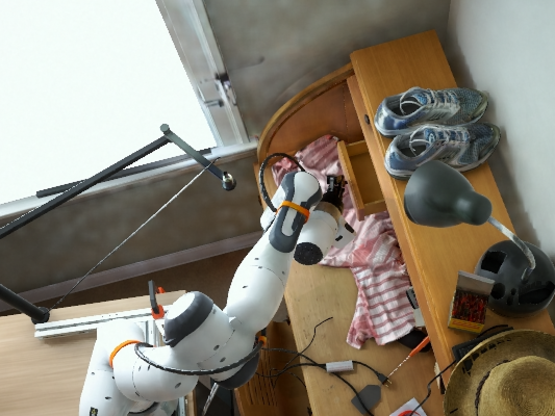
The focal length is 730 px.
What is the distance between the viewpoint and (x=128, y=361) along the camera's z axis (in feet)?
4.885

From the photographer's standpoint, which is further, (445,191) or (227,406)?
(227,406)

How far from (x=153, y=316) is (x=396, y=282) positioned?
681 millimetres

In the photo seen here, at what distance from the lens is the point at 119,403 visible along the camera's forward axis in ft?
5.164

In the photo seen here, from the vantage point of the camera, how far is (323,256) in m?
1.670

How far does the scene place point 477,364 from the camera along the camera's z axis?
1.471 meters

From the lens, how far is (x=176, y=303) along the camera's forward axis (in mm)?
1409

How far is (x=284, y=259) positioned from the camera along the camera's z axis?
1511 mm

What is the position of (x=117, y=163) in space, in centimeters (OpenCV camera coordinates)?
(-41.9, -11.6, 189.5)

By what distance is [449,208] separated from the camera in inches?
48.61

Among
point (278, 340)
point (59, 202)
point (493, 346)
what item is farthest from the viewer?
point (278, 340)

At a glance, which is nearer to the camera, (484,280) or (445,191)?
(445,191)

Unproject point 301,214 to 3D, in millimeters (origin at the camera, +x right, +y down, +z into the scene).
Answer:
(52, 15, 1577)

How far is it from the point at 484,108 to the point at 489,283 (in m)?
0.496

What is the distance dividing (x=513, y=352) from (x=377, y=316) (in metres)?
0.551

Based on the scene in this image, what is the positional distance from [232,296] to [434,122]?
0.638 metres

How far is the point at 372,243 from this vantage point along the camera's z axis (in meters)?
2.016
